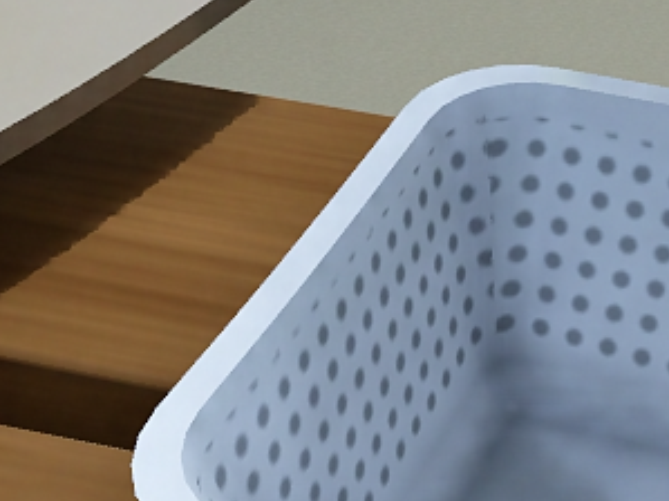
Tell me the distance between the camera and point (220, 361).
roughly 145 millimetres
Please determine whether point (623, 19) is closer to the camera than point (104, 5). Write 1 for yes and 0 for no.
0
Point (168, 452) — depth?
roughly 136 millimetres
